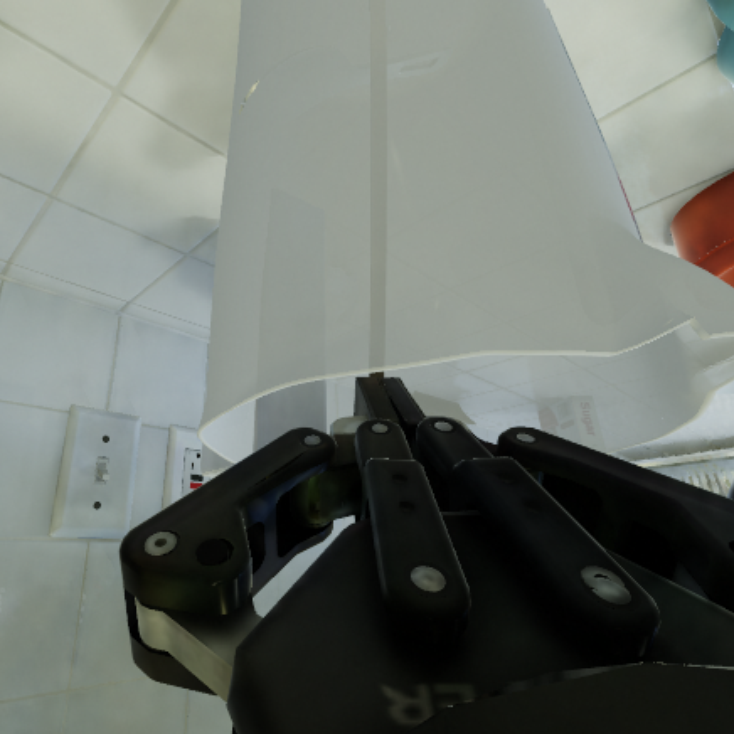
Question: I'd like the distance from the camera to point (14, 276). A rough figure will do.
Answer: ~38 cm

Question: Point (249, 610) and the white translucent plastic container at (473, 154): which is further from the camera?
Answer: the white translucent plastic container at (473, 154)

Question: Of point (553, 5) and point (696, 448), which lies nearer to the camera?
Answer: point (553, 5)

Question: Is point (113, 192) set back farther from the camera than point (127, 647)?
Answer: no

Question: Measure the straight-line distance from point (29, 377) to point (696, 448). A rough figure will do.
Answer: ~146 cm

